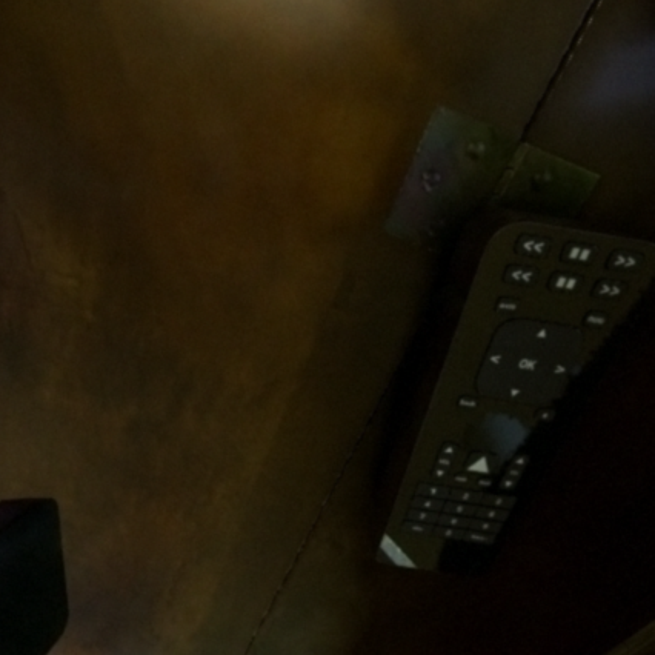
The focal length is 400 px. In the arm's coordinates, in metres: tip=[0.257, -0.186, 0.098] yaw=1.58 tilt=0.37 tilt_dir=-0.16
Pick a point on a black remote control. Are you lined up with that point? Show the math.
Black remote control: pixel (581, 282)
Going straight down, the gripper lands at: (345, 307)
Offset right in the picture ~ 0.071 m
Offset up in the picture ~ 0.020 m
Picture right, in the arm's axes = (cos(yaw), sin(yaw)) = (cos(1.58), sin(1.58)) = (-0.009, 1.000)
Picture up, in the arm's axes = (-sin(yaw), cos(yaw)) = (-1.000, -0.009)
Move = offset right * picture right + offset up * picture up = 0.071 * (-0.009, 1.000) + 0.020 * (-1.000, -0.009) = (-0.021, 0.071) m
Goal = tip + move = (0.257, -0.186) + (-0.021, 0.071) = (0.236, -0.115) m
Length of the move = sqrt((-0.021)**2 + 0.071**2) = 0.074 m
Lined up (within 0.02 m)? 0.074 >= 0.02, so no
